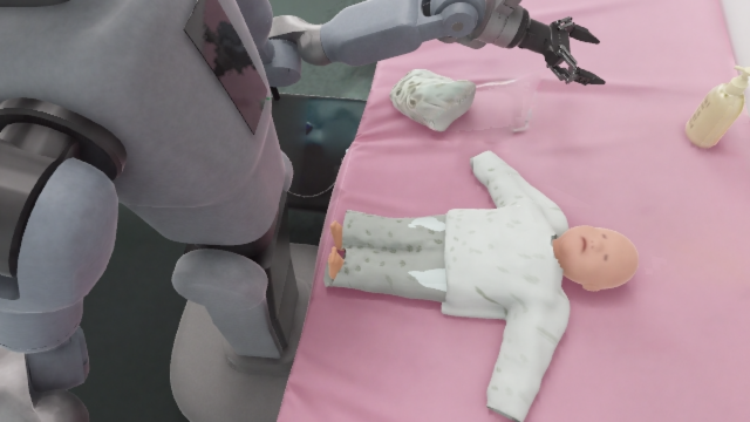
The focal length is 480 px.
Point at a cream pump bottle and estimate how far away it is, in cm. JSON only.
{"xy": [704, 130], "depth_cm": 90.8}
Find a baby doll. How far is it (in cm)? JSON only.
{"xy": [602, 269], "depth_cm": 73.8}
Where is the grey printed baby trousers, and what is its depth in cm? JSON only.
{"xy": [379, 253], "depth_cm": 82.4}
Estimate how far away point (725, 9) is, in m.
1.125
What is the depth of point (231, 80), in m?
0.492
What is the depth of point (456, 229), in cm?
79.5
